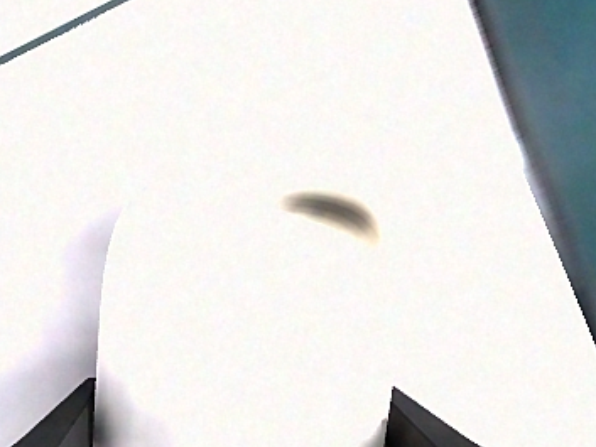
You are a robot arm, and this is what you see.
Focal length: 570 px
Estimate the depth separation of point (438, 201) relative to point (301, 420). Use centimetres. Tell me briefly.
Point (438, 201) is 5.8 centimeters farther back.
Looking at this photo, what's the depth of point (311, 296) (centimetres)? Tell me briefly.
The camera is 9.5 centimeters from point (311, 296).
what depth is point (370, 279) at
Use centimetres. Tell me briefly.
Close to 9.9 centimeters.
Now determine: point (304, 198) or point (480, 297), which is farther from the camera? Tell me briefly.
Probably point (480, 297).
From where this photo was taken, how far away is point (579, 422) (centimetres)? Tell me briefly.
15.9 centimeters, roughly.
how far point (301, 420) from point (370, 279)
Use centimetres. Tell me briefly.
My estimate is 2.7 centimeters.
